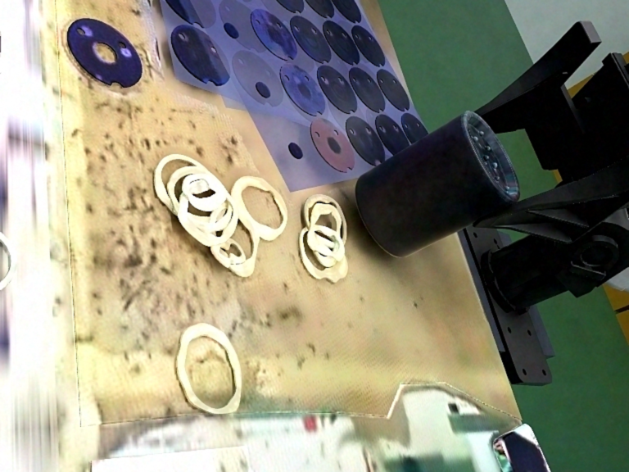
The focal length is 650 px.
The distance of the black cylinder near (417, 208) from the cream ring near (264, 233) is about 0.110 m.
The scene depth at the cream ring near (264, 233) is 0.412 m.
Pixel (219, 219) has a depth from the camera of 0.388 m.
The camera is separated from the black cylinder near (417, 208) by 0.449 m.
In camera coordinates, pixel (477, 236) has a depth of 0.646 m.
The z-distance from the camera to pixel (44, 234) is 0.304 m.
